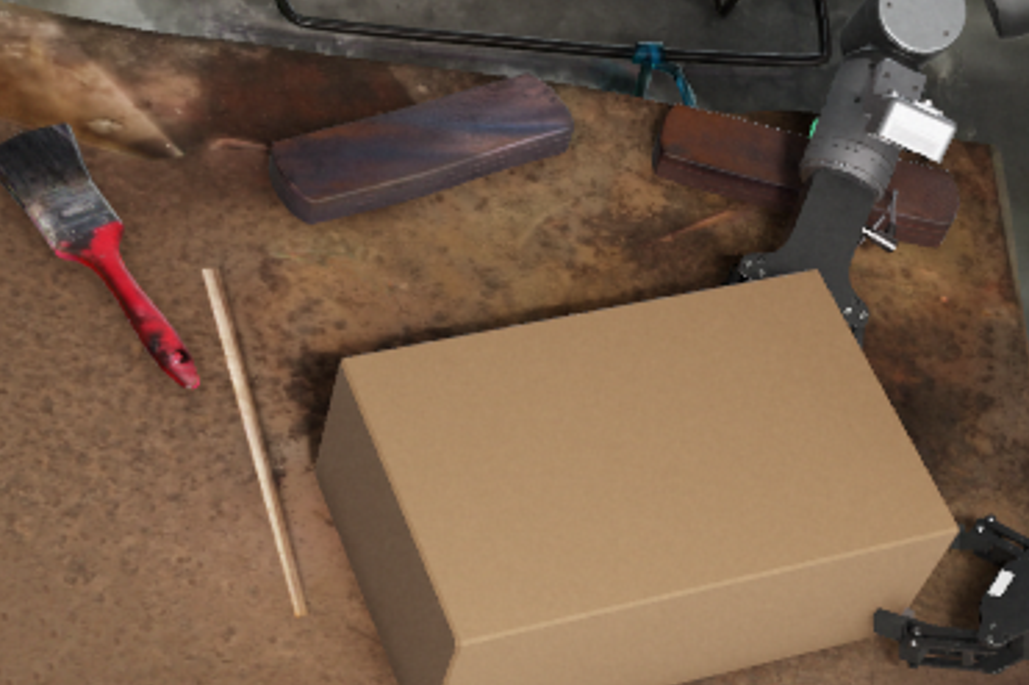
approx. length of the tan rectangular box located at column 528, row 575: 0.33 m.
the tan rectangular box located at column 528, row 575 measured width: 0.22 m.
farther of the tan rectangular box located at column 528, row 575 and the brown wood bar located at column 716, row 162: The brown wood bar.
